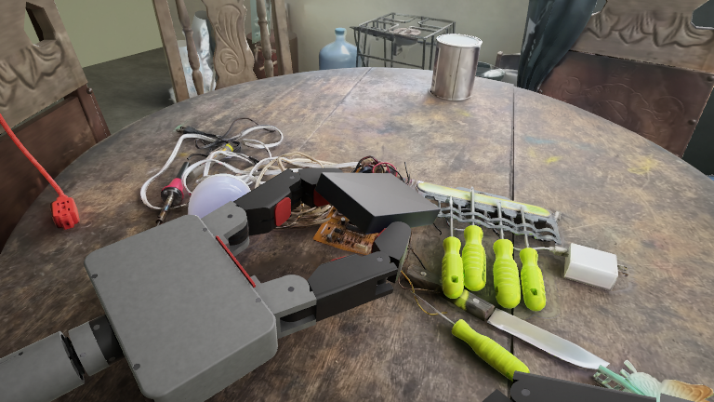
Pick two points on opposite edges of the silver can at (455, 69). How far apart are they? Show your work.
True size ~ 12.4 cm
Opposite edges: (452, 100), (458, 45)
Size in the image = sqrt((458 - 452)**2 + (100 - 45)**2) = 55 px
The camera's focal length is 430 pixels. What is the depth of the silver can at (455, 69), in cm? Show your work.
Depth = focal length * true size / size in the image = 430 * 12.4 / 55 = 96.9 cm
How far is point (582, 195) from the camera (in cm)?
71.6
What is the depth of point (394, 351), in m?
0.452
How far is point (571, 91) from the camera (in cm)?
120.1
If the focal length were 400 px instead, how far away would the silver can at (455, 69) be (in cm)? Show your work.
Depth = focal length * true size / size in the image = 400 * 12.4 / 55 = 90.2 cm
